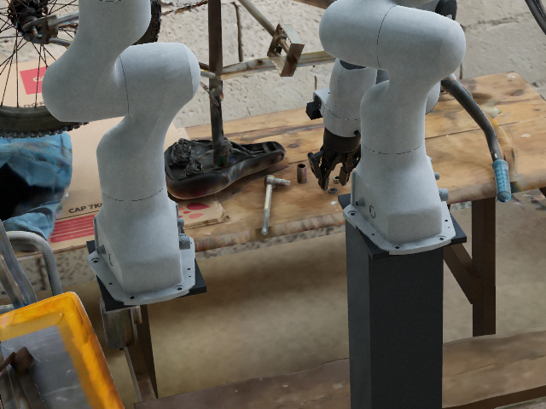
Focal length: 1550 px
### From where the camera sits, does point column 431, row 208 lie nearer than the silver ratchet wrench at column 268, row 180? Reply YES or NO.
YES

### From where the camera sits, does point column 23, row 164 lie nearer than point column 2, row 89? Reply YES or NO.
YES

### From where the camera sits, does the upside-down bicycle at column 226, row 166 lie nearer than point column 63, row 400? Reply YES or NO.
NO

### What distance is point column 12, row 271 from the camera at? Round it.
2.9 m from the camera.

### Estimate the camera's range to point column 289, row 34. Round it.
Point column 289, row 34 sits about 3.0 m away.

### Depth estimate for point column 286, row 25, please. Round it.
Somewhere near 3.0 m.

### Please give distance of the silver ratchet wrench at column 268, row 180 from point column 286, row 25. Round it.
Roughly 0.4 m in a straight line.

